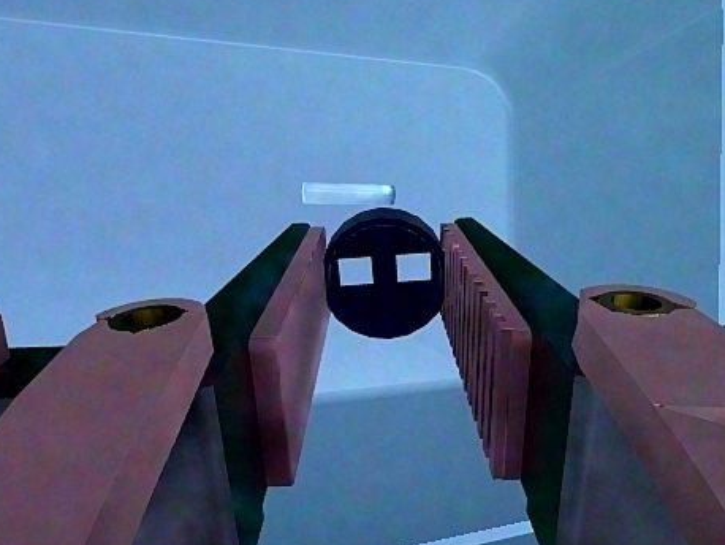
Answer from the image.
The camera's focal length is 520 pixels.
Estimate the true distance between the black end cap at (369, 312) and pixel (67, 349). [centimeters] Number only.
8

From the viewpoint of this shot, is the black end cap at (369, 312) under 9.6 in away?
Yes

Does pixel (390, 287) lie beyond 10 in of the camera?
No

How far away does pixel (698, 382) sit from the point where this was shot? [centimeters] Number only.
3

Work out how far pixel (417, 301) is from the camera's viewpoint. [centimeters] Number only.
11

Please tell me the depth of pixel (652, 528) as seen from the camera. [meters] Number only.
0.04

